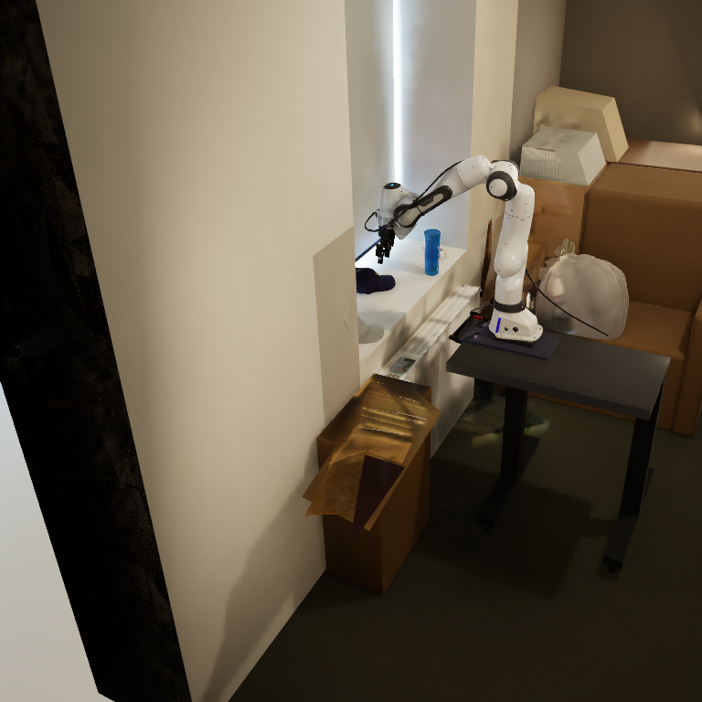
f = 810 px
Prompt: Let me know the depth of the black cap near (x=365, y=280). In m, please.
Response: 3.83 m

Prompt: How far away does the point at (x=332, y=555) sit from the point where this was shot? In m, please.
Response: 3.38 m

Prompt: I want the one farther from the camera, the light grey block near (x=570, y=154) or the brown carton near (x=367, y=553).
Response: The light grey block

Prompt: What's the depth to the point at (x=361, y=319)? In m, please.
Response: 3.51 m

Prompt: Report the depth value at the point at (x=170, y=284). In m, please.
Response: 2.16 m

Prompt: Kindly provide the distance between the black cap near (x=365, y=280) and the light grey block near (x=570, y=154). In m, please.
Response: 1.40 m

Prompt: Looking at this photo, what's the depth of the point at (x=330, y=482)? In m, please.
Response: 2.86 m

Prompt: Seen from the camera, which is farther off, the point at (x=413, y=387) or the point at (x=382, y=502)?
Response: The point at (x=413, y=387)

